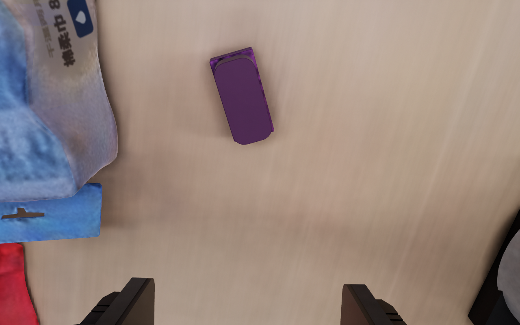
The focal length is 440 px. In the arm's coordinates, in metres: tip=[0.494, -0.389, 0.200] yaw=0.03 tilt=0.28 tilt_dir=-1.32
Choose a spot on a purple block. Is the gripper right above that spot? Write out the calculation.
Purple block: pixel (253, 115)
Spot straight below the gripper: (238, 143)
Error right in the picture ≈ 0.011 m
Error up in the picture ≈ 0.020 m
Picture right, in the arm's axes = (cos(yaw), sin(yaw)) = (cos(0.03), sin(0.03)) = (1.000, 0.030)
Picture up, in the arm's axes = (-sin(yaw), cos(yaw)) = (-0.030, 1.000)
Move = error right × picture right + error up × picture up = 0.011 × (1.000, 0.030) + 0.020 × (-0.030, 1.000) = (0.010, 0.020) m
Target = tip + move = (0.494, -0.389) + (0.010, 0.020) = (0.504, -0.369) m
Distance to move = √(0.010² + 0.020²) = 0.022 m
Lined up (within 0.02 m)? 0.022 ≥ 0.02, so no
